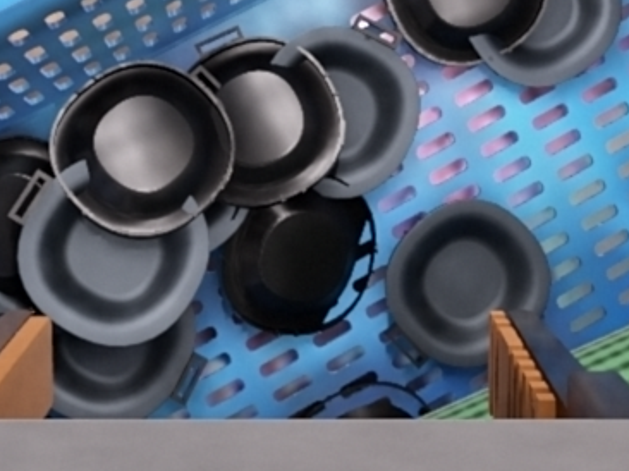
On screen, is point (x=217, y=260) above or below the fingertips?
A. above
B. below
A.

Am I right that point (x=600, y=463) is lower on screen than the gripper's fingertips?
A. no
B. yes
B.

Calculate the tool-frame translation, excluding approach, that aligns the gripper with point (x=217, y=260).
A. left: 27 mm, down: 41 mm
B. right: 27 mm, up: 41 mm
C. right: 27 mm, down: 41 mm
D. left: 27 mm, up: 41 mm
A.

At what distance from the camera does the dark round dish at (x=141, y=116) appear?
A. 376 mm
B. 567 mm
A.

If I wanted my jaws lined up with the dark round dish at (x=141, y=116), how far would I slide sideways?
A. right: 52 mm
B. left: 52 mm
B.

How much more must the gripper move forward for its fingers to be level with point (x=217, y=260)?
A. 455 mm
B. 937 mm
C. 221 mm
C.

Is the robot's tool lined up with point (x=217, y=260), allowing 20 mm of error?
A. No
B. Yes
A.

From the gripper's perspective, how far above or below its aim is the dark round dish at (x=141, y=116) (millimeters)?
up: 13 mm

